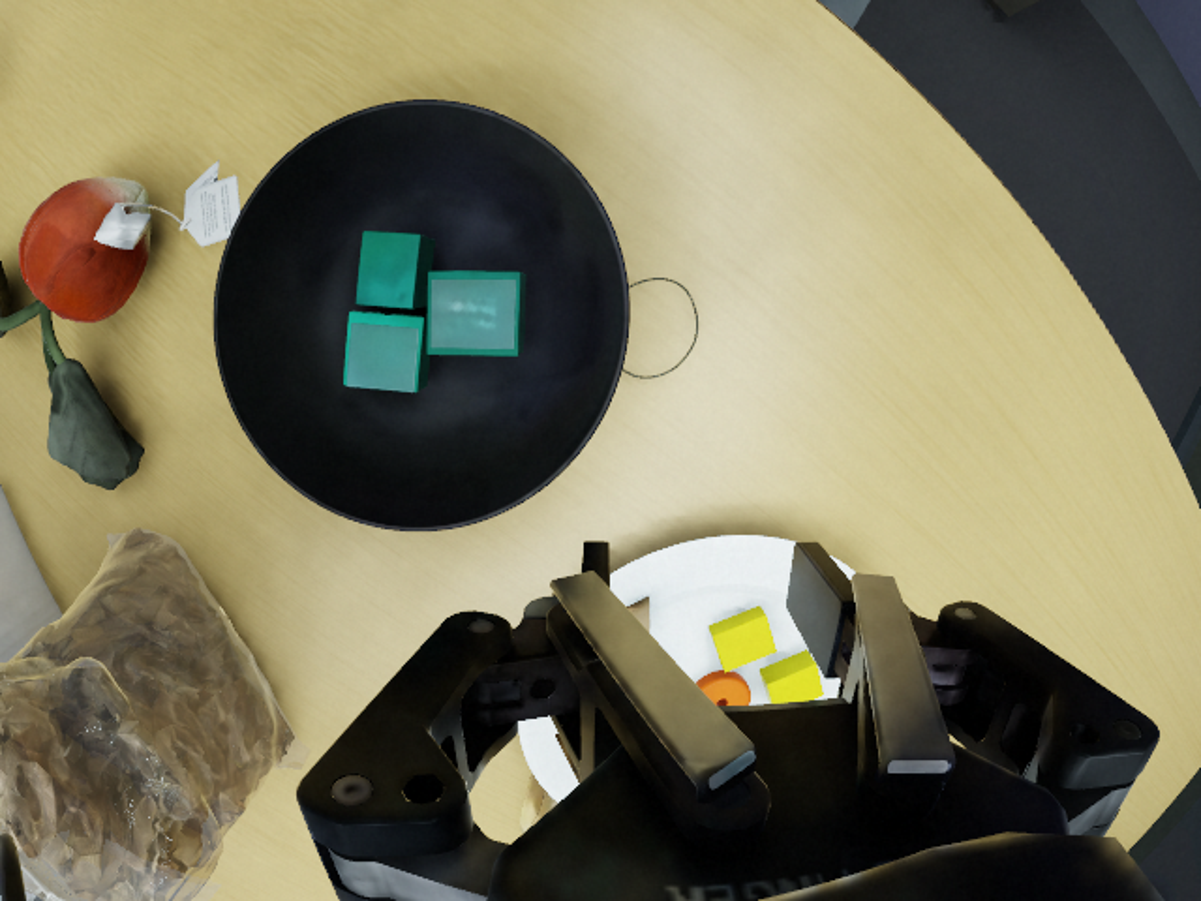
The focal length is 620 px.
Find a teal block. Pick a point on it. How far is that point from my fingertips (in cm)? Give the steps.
Where the fingertips would meet: pixel (698, 570), depth ≈ 17.0 cm
Teal block: pixel (376, 355), depth ≈ 25.5 cm
Ahead = object depth - fingertip depth = 25.5 - 17.0 = 8.5 cm
Right of the fingertips ≈ -12.6 cm
Down from the fingertips ≈ -7.5 cm
Straight-line distance = √(ahead² + right² + down²) = √(8.5² + (-12.6)² + (-7.5)²) = 16.9 cm
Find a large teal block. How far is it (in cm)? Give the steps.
Pixel: (490, 308)
Opposite edges: (427, 313), (524, 313)
Apparent span = 524 - 427 = 97 px
Actual span ≈ 4.2 cm
Distance = focal length · actual span / apparent span = 620 · 4.2 / 97 = 26.8 cm
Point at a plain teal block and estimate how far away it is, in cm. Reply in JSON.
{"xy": [393, 269], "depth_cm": 24.0}
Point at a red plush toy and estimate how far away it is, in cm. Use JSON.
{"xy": [79, 228], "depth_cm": 20.0}
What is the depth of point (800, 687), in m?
0.325
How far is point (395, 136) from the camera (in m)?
0.222
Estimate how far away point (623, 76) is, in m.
0.263
